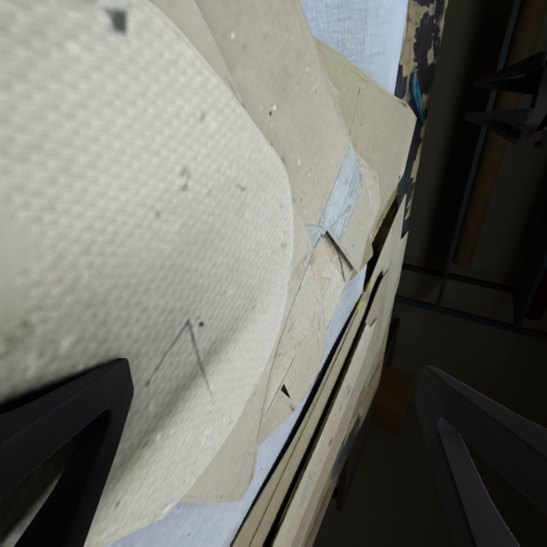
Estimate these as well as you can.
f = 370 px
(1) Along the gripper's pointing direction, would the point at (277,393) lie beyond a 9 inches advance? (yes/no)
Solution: No
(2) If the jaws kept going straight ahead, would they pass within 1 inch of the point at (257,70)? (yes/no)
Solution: No
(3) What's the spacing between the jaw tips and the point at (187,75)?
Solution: Looks like 3.6 inches.
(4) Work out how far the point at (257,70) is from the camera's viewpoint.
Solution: The point at (257,70) sits about 5.6 inches away.
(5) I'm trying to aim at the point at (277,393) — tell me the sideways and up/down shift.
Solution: It needs 0.0 inches to the right and 4.1 inches down.
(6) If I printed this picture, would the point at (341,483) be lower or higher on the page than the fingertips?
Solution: The point at (341,483) is lower in the picture.
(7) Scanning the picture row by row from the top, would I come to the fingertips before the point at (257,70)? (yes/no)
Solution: No.
